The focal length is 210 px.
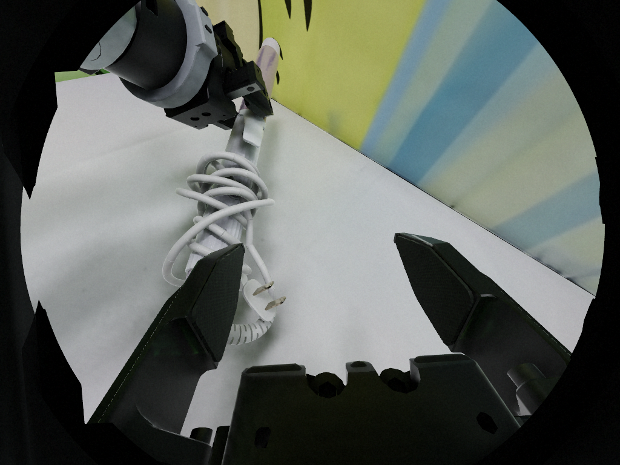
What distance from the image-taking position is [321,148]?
1.200 feet

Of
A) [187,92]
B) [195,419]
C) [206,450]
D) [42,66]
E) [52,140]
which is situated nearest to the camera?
[42,66]

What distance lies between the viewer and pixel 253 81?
0.441ft

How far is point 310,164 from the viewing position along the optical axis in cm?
33.7

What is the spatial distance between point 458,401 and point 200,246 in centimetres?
13.1

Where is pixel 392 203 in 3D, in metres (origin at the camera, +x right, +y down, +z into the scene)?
(0.128, -0.045, 0.325)

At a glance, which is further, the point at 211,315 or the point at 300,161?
the point at 300,161

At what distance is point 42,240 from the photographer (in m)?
0.199

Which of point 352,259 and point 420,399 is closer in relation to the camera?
point 420,399

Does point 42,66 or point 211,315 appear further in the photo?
point 211,315

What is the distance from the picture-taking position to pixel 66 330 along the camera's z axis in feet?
0.548

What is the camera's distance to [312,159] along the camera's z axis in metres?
0.345

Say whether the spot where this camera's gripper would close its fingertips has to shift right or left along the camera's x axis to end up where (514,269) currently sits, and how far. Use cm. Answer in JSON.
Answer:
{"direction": "right", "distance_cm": 28.9}

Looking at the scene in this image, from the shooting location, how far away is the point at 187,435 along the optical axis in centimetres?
14.9

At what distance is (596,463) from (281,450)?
0.025 m

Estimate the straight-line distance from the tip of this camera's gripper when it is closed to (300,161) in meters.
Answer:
0.256

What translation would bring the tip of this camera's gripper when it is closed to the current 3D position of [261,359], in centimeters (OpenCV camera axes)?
(-4.8, 10.5, 7.1)

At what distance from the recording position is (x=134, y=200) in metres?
0.241

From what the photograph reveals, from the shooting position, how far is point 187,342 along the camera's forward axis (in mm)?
63

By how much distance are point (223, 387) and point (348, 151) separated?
369 millimetres

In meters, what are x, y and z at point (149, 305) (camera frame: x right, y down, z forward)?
(-0.144, 0.065, 0.188)

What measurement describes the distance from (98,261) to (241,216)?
16.6cm

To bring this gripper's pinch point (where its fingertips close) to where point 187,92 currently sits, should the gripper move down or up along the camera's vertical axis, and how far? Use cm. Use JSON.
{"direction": "up", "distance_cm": 8.8}

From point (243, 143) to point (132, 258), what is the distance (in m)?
0.158

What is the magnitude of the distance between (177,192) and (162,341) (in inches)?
4.44

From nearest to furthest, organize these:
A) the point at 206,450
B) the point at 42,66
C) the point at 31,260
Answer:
the point at 42,66 < the point at 206,450 < the point at 31,260

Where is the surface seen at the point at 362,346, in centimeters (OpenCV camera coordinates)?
(5.2, 11.2, 20.5)
